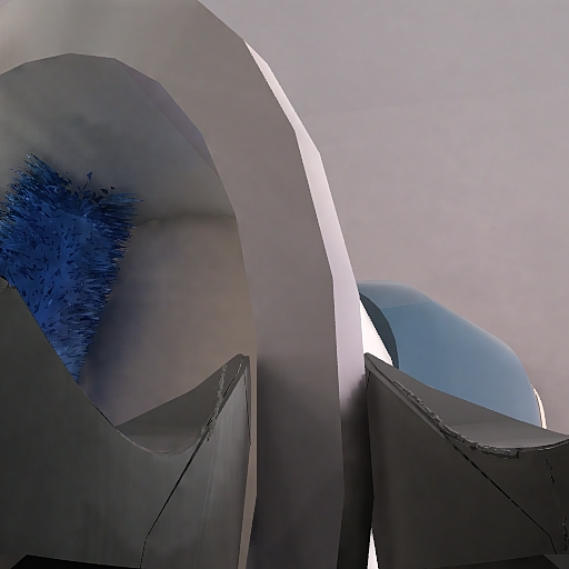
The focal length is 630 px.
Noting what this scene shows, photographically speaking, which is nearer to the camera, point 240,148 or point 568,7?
point 240,148

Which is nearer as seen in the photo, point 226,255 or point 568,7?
point 226,255

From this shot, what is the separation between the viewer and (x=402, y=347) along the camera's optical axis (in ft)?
0.886

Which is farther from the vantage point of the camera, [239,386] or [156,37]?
[156,37]

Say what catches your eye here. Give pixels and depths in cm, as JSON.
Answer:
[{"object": "blue feather duster", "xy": [59, 257], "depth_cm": 28.7}]

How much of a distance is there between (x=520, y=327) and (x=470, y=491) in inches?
20.13

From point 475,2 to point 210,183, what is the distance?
0.517 m

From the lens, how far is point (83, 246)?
0.292 meters

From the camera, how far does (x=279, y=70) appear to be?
796 mm

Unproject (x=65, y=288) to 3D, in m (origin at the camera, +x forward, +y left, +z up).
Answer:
(0.294, 0.103, -0.002)

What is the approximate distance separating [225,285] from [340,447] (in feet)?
0.634

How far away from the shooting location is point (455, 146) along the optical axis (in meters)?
0.624

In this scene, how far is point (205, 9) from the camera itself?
0.554 feet

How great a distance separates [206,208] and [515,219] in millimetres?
362

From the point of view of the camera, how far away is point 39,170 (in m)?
0.297

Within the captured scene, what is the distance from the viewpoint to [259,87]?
14.6cm

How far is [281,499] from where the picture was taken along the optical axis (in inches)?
4.41

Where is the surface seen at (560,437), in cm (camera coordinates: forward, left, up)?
(6.7, -3.0, -1.6)
